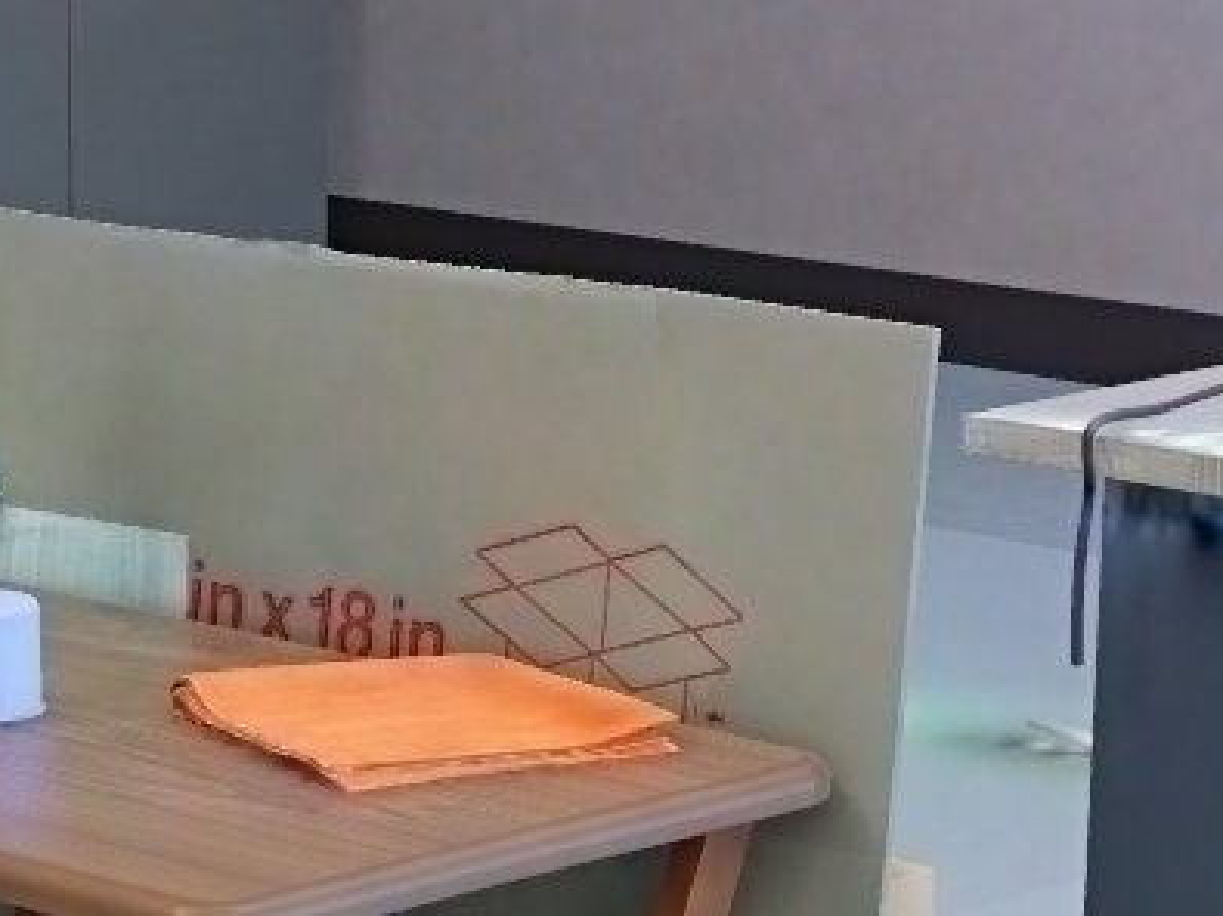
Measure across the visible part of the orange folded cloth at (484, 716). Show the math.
True size ≈ 16.1 cm
Endpoints: (229, 735), (649, 705)
Size in the image = √((649 − 229)² + (735 − 705)²) = 421 px
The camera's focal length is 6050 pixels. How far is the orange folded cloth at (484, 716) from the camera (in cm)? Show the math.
Distance from the camera = focal length × true size / size in the image = 6050 × 16.1 / 421 = 231.4 cm
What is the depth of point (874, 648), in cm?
228.1
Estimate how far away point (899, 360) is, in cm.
226.1
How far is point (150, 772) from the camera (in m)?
2.283
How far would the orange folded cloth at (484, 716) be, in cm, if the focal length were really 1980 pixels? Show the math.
Distance from the camera = focal length × true size / size in the image = 1980 × 16.1 / 421 = 75.7 cm
